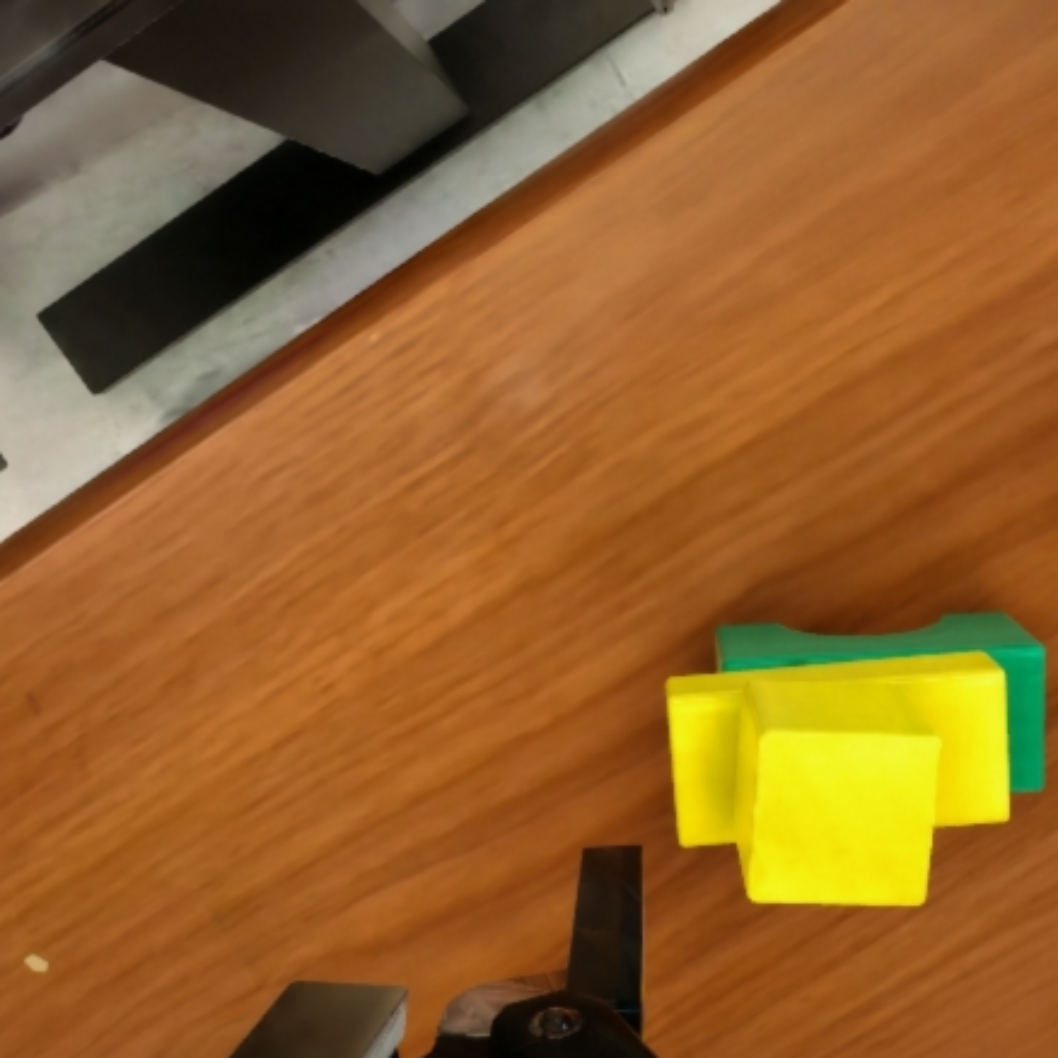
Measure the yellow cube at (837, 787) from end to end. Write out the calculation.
Actual span ~ 3.9 cm
Opposite edges: (834, 903), (840, 684)
Span in the image = sqrt((840 - 834)**2 + (903 - 684)**2) = 219 px
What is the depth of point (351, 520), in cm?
28.0
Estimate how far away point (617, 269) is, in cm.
27.0
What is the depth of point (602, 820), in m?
0.293
